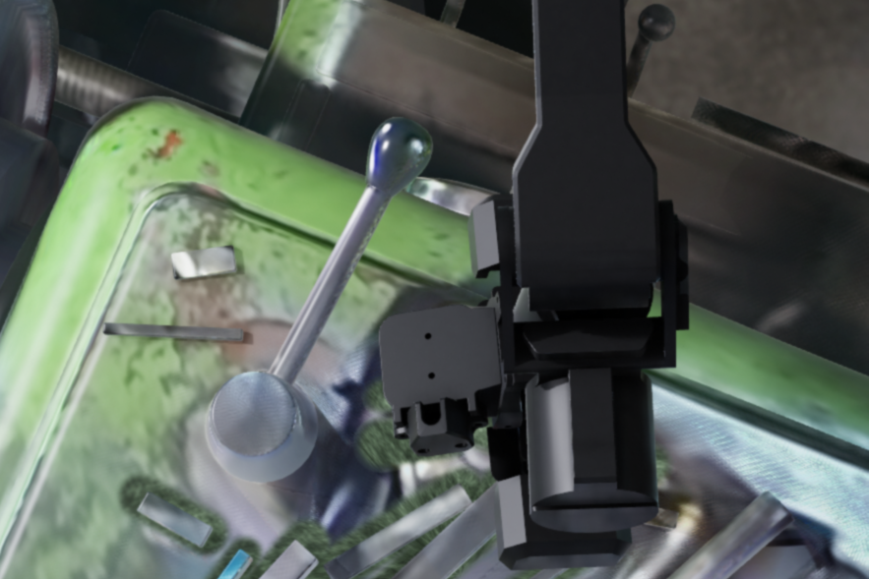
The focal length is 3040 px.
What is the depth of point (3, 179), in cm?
169.8
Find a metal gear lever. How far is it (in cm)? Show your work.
Location: (265, 435)
Edge pixels: (236, 476), (414, 121)
Apparent span = √((414 − 236)² + (476 − 121)²) = 397 px
Physical span ≈ 20.3 cm
Distance = focal length × physical span / apparent span = 3040 × 20.3 / 397 = 155.4 cm
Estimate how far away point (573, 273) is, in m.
1.295
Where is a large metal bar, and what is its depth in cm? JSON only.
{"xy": [454, 553], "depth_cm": 155.9}
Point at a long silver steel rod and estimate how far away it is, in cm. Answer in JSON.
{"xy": [724, 563], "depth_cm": 154.2}
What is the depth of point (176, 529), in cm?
157.3
